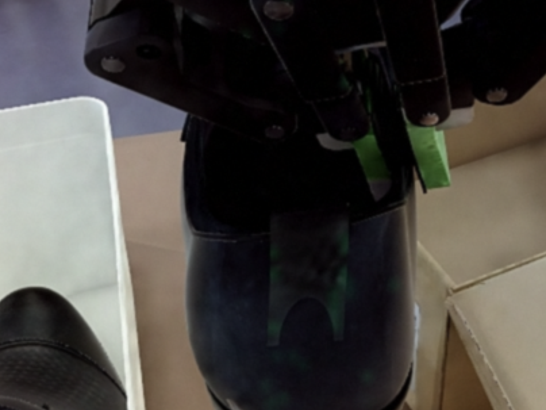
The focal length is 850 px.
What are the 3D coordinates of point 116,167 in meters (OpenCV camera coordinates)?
(-0.122, -0.030, 0.677)

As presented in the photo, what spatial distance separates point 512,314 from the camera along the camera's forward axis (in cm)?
38.6

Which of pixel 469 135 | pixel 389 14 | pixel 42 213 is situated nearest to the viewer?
pixel 389 14

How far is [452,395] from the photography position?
1.429 feet

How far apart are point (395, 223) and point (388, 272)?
0.01m

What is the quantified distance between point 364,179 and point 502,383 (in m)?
0.11

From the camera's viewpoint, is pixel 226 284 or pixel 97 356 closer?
pixel 226 284

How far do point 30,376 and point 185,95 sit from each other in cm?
27.2

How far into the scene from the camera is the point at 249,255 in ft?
0.69

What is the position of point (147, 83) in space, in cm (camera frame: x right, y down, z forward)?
(-3.0, -2.9, 20.8)

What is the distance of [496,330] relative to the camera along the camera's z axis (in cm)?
38.2

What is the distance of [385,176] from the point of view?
0.25 m

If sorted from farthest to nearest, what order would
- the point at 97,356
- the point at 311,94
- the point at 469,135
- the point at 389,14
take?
the point at 469,135
the point at 97,356
the point at 311,94
the point at 389,14

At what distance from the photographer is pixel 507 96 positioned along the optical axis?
21.3 centimetres

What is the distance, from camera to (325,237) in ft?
0.65

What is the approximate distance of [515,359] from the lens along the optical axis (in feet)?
1.24

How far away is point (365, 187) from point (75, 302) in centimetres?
28.1

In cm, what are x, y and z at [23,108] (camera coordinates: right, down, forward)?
(-13.9, -5.4, 48.5)

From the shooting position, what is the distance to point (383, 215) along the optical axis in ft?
0.69

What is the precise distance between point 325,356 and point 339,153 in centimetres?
17.0

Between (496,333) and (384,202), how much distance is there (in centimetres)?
19.7

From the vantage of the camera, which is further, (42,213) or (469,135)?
(469,135)

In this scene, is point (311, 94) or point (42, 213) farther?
point (42, 213)
